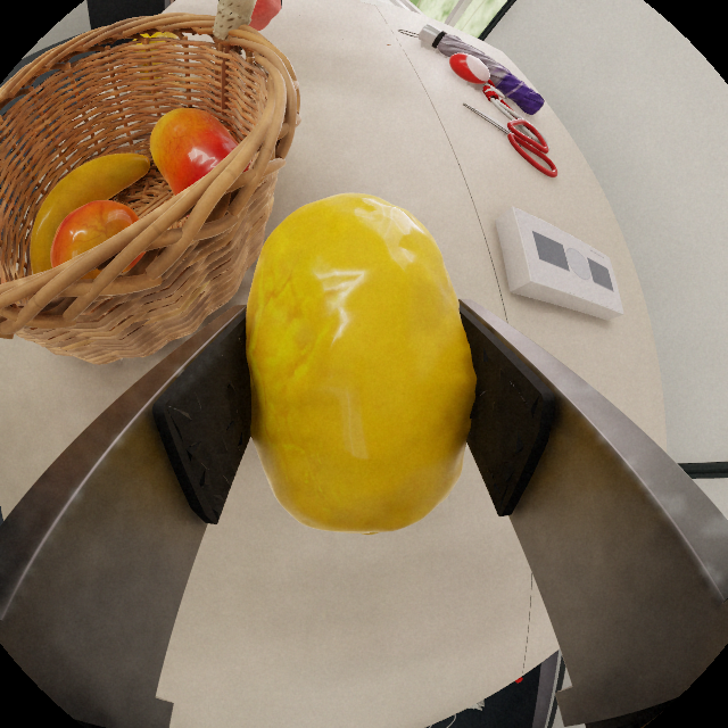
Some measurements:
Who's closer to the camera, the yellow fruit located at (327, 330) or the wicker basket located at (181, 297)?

The yellow fruit

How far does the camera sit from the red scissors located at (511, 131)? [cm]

32.0 cm

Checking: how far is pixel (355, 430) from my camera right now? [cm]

4.8 cm

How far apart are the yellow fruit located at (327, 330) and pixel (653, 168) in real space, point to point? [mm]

878 mm

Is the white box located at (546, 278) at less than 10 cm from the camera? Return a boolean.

False

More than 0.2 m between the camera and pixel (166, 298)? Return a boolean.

False

